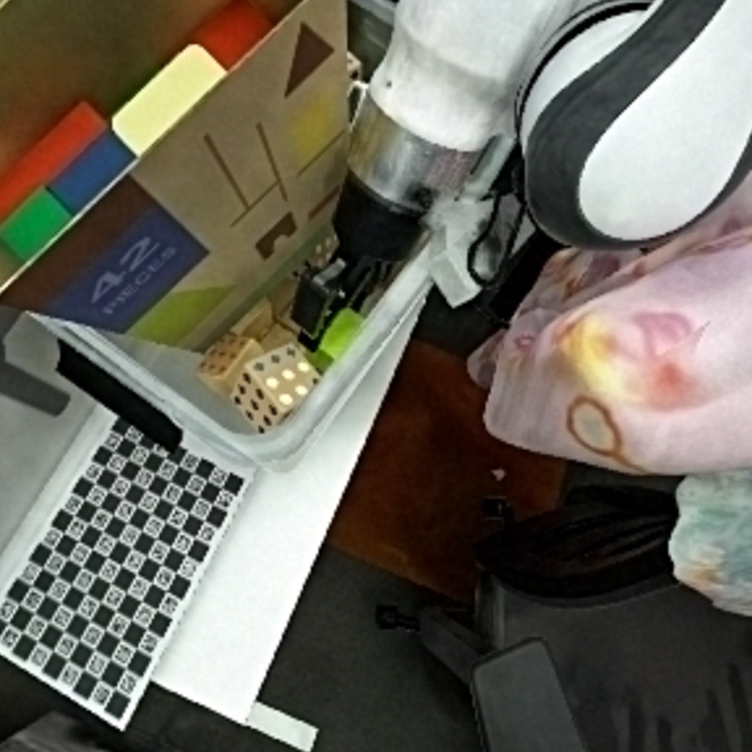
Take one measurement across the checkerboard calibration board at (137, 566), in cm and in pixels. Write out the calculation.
True span: about 18.9 cm
Opposite edges: (52, 513), (190, 599)
Apparent span = sqrt((190 - 52)^2 + (599 - 513)^2) = 163 px
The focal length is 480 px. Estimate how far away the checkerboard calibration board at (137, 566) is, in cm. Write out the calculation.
Distance = focal length * true span / apparent span = 480 * 18.9 / 163 = 55.7 cm
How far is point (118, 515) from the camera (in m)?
0.547
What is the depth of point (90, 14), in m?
0.249
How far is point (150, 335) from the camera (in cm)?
36.9
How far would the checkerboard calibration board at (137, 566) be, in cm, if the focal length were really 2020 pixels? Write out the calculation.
Distance = focal length * true span / apparent span = 2020 * 18.9 / 163 = 234.2 cm
